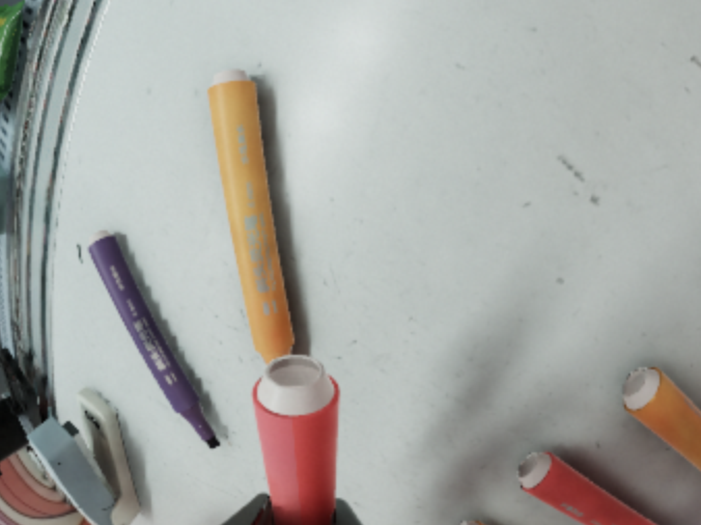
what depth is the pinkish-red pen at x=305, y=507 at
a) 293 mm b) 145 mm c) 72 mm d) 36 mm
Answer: c
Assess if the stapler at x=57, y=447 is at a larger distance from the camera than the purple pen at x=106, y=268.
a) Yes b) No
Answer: a
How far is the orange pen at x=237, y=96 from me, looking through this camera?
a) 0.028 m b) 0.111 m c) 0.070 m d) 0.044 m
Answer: b
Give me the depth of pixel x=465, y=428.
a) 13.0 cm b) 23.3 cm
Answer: a
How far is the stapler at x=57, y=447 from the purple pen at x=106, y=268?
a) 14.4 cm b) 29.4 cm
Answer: a
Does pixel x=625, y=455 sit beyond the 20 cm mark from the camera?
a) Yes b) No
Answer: b
